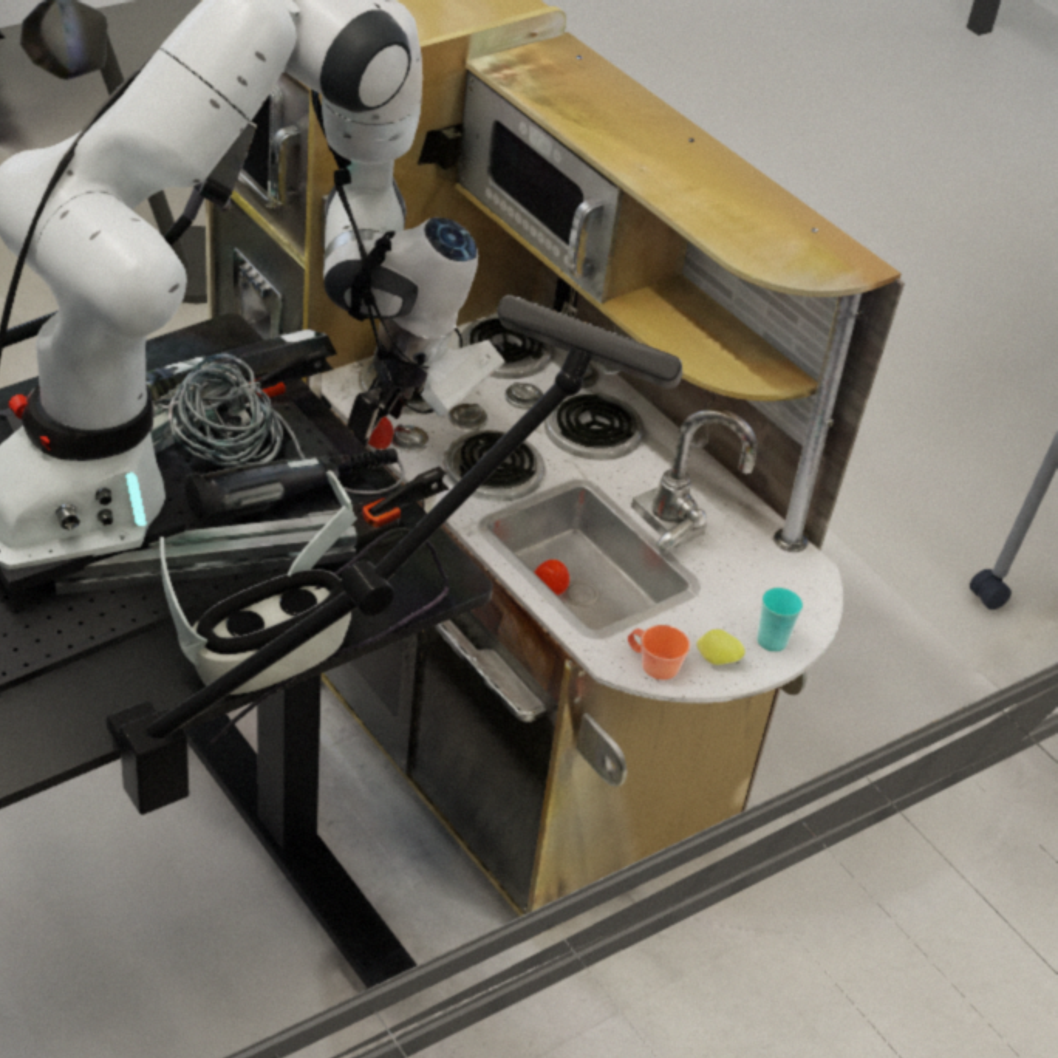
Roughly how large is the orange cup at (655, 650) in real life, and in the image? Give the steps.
Physical size ≈ 6.1 cm
Opposite edges: (645, 671), (668, 625)
Size in pixels = √((668 − 645)² + (671 − 625)²) = 51 px
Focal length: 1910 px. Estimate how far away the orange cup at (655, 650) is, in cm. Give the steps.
Depth = focal length × physical size / size in pixels = 1910 × 6.1 / 51 = 228.5 cm
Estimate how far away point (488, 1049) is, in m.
2.535
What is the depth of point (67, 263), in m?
1.819
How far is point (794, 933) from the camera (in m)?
2.711
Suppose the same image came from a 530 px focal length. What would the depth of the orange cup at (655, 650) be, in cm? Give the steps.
Depth = focal length × physical size / size in pixels = 530 × 6.1 / 51 = 63.4 cm
